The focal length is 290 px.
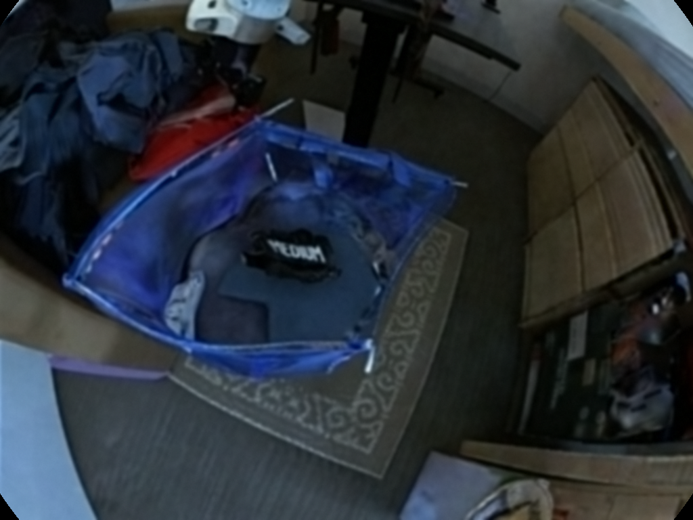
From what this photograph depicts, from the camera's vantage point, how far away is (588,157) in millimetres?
826

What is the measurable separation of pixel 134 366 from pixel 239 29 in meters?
0.662

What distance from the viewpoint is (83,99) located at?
0.855 ft

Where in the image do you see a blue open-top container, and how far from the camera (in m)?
[129, 272], 0.309 m

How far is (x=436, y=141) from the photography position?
133.5 centimetres

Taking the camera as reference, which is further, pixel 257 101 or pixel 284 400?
pixel 284 400

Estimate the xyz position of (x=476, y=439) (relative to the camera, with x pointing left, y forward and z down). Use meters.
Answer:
(-0.446, 0.784, 0.613)

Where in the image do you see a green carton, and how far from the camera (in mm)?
(563, 357), 692 mm

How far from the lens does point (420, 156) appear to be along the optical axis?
1263 millimetres

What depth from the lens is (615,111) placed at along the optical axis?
0.676 metres

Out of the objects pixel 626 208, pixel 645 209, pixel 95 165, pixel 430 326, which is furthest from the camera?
pixel 430 326

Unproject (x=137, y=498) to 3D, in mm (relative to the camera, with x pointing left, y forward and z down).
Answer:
(662, 511, 756)

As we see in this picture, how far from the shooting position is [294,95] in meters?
1.313

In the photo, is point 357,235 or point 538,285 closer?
point 357,235

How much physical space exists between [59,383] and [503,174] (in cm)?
220.3

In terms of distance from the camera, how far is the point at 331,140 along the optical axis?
1.283 ft

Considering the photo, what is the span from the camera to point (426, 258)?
102.7 cm

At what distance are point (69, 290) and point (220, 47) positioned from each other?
1.478ft

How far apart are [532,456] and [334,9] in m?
1.046
